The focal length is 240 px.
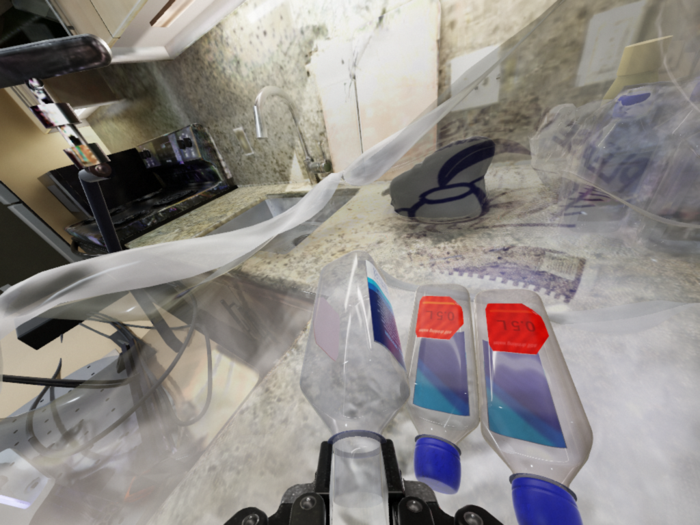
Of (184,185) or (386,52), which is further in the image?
(184,185)

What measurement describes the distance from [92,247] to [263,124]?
1067 millimetres

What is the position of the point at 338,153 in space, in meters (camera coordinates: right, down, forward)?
(-0.044, -0.398, 0.863)

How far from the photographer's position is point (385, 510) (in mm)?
104

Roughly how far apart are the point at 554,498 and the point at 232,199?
4.310 feet

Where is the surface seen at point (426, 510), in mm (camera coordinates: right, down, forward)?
(27, 87, 82)

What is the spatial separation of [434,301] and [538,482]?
0.15 meters

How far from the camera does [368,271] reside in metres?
0.21

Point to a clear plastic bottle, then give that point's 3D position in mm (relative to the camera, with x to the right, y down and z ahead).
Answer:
(447, 321), at (94, 57, 229)

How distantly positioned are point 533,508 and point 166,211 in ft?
4.65

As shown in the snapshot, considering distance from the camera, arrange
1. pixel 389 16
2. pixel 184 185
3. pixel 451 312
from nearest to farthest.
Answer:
pixel 451 312 → pixel 389 16 → pixel 184 185

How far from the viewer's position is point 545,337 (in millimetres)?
190

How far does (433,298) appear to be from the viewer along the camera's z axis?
260mm

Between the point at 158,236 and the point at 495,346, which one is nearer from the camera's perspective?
the point at 495,346

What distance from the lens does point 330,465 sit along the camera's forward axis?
0.11m

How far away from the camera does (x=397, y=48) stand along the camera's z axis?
0.62m

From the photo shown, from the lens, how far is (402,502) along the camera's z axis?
8.6 centimetres

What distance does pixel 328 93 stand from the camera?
0.78 metres
